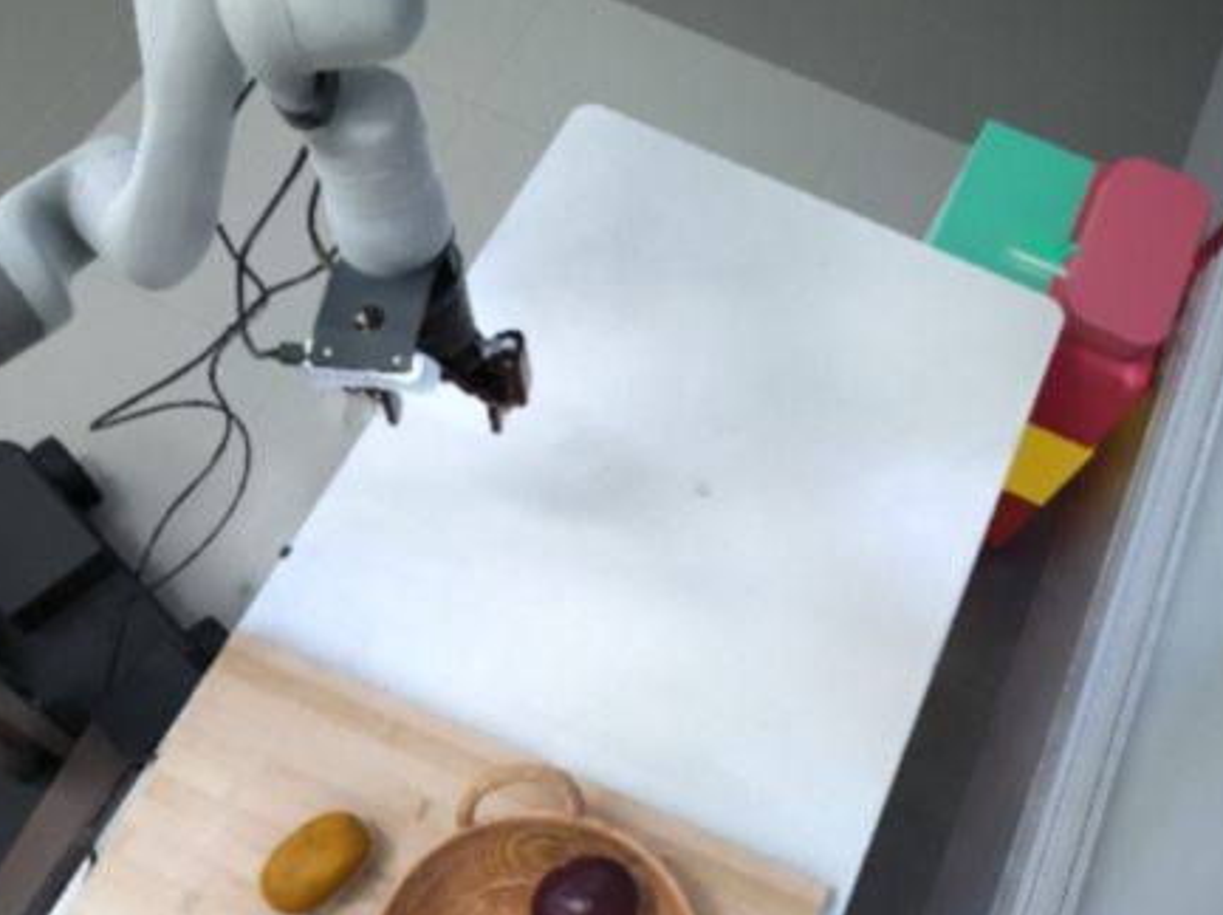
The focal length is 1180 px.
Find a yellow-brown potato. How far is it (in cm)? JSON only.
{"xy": [323, 862], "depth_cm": 93.1}
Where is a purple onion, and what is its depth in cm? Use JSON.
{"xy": [586, 913], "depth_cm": 89.2}
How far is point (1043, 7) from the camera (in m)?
2.246
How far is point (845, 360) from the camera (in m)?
1.244
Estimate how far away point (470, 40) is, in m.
2.103
